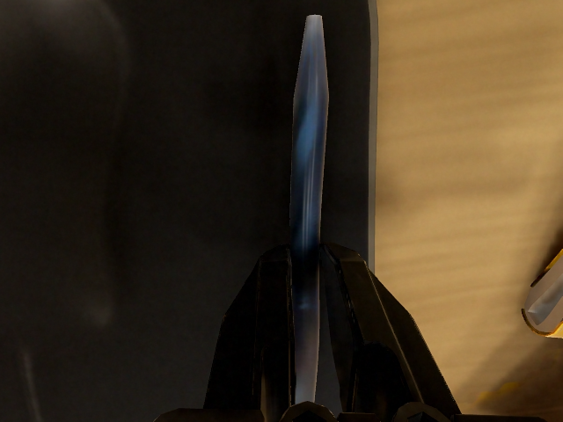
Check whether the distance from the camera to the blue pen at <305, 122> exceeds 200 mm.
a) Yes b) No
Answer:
b
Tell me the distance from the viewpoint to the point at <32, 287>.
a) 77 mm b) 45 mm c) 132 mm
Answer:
c
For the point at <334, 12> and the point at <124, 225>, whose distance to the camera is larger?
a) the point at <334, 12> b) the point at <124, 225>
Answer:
b
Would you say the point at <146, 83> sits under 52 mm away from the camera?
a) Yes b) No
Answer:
b
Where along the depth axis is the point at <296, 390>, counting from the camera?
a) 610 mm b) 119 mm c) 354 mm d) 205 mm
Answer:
b
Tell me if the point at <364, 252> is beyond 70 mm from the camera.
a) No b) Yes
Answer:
b
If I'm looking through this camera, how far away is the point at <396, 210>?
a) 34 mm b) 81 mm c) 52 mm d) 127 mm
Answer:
d
